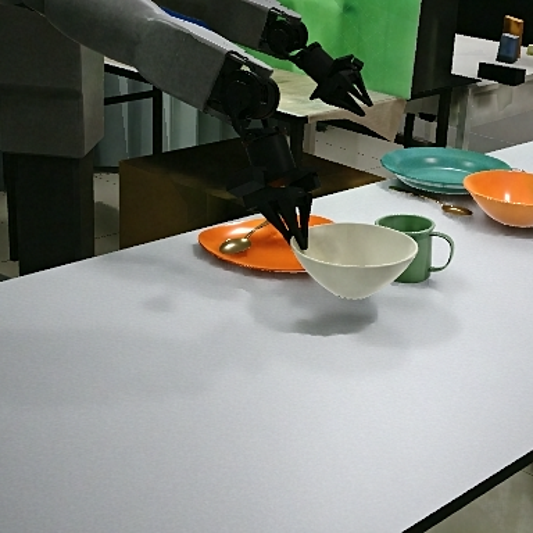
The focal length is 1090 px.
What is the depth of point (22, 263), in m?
2.116
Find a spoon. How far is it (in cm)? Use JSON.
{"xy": [226, 247], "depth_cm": 165.6}
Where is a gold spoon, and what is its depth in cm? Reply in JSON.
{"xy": [458, 210], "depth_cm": 192.3}
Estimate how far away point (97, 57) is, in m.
2.064
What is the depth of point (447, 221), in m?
1.868
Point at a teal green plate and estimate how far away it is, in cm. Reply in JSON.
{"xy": [425, 165], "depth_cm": 214.8}
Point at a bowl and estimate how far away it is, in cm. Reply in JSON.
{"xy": [364, 269], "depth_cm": 137.6}
